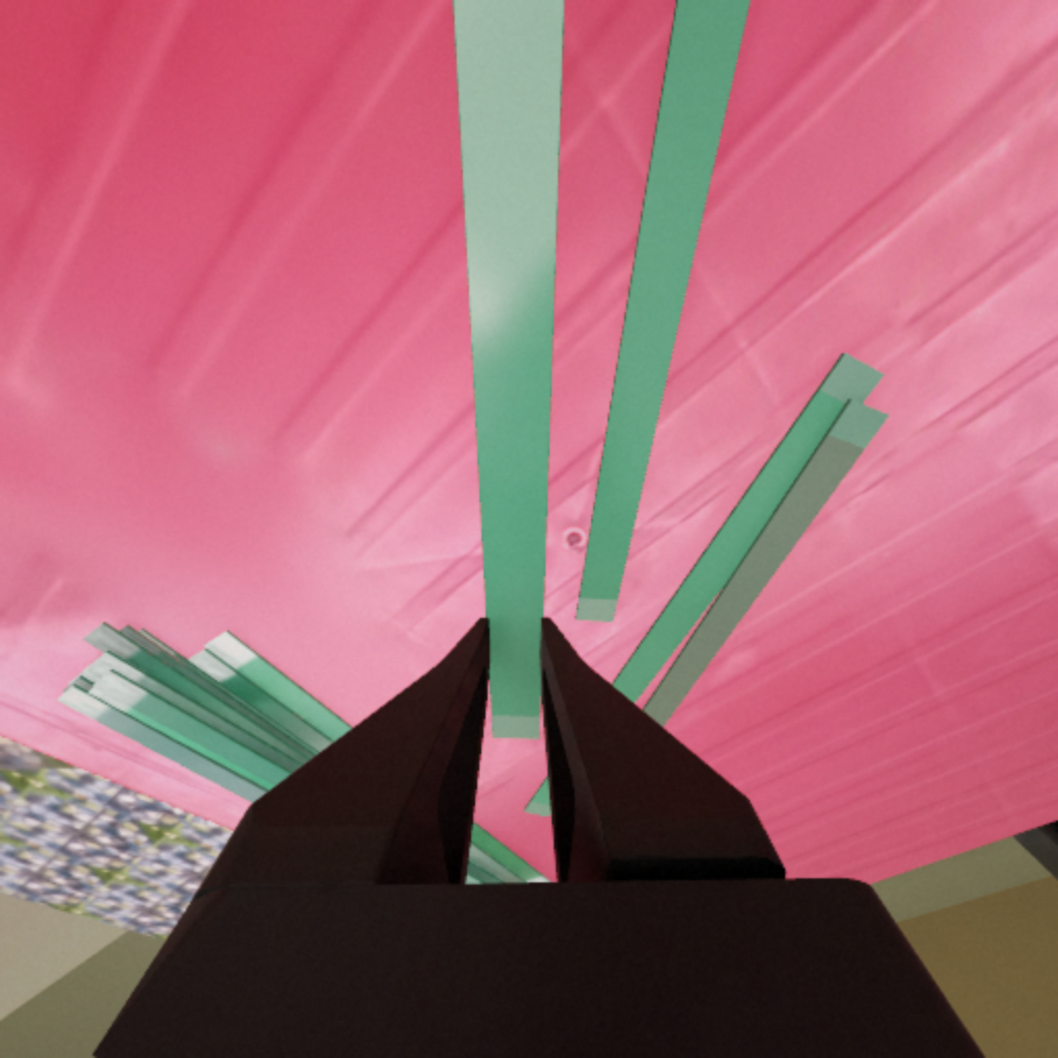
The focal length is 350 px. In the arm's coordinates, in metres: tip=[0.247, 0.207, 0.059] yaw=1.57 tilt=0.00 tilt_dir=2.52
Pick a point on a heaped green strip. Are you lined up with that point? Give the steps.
Heaped green strip: pixel (253, 664)
Where the gripper would land: (517, 562)
Gap right in the image ≈ -0.133 m
Gap up in the image ≈ -0.057 m
Image right, in the arm's axes = (cos(yaw), sin(yaw)) = (cos(1.57), sin(1.57)) = (0.001, 1.000)
Image up, in the arm's axes = (-sin(yaw), cos(yaw)) = (-1.000, 0.001)
Move = gap right · image right + gap up · image up = -0.133 · (0.001, 1.000) + (-0.057) · (-1.000, 0.001) = (0.057, -0.133) m
Target = tip + move = (0.247, 0.207) + (0.057, -0.133) = (0.304, 0.074) m
Distance to move = √(0.057² + (-0.133)²) = 0.145 m
Lined up (within 0.02 m)? 0.145 ≥ 0.02, so no
